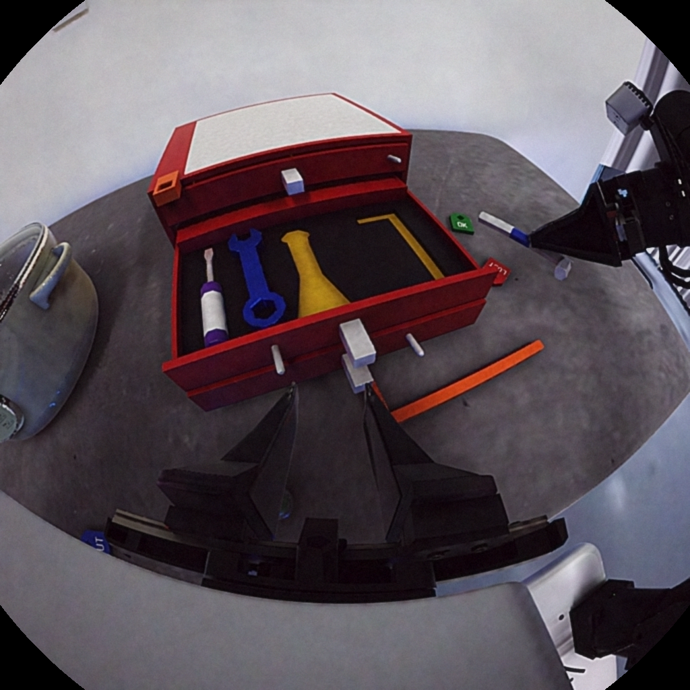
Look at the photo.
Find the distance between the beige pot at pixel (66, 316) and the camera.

8.1 inches

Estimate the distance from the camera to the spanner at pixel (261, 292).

7.8 inches

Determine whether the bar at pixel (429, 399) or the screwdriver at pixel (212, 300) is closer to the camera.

the screwdriver

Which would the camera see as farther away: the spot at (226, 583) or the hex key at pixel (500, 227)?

the hex key at pixel (500, 227)

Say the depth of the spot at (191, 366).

6.3 inches

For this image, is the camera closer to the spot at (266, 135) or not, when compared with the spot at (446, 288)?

no

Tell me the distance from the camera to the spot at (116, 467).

7.9 inches

